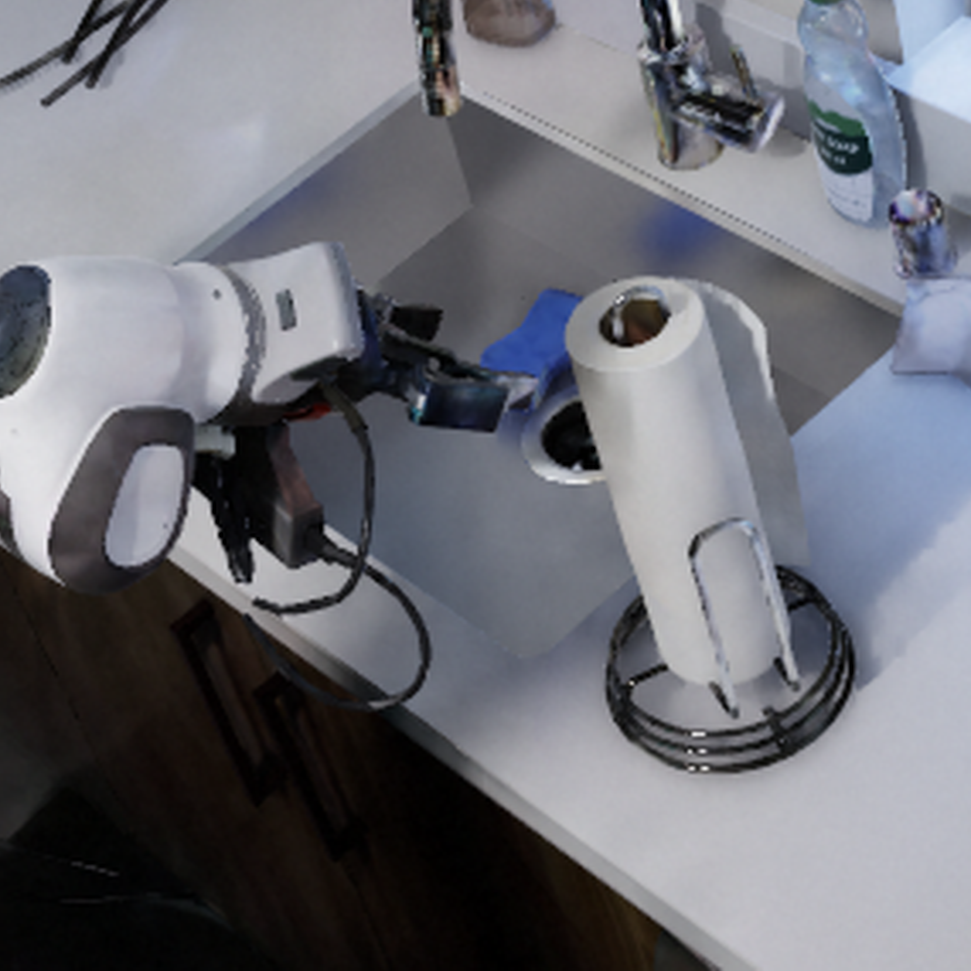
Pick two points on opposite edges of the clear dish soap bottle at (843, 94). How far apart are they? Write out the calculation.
Physical size ≈ 6.1 cm
Endpoints: (808, 100), (888, 87)
Size in pixels = sqrt((888 - 808)^2 + (100 - 87)^2) = 81 px
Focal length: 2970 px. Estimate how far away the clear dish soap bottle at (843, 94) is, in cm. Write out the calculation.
Distance from the camera = focal length * physical size / size in pixels = 2970 * 6.1 / 81 = 223.7 cm
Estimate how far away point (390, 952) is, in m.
2.50
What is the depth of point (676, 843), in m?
1.89
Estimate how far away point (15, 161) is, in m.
2.59
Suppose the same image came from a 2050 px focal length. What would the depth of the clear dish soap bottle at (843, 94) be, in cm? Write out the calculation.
Distance from the camera = focal length * physical size / size in pixels = 2050 * 6.1 / 81 = 154.4 cm
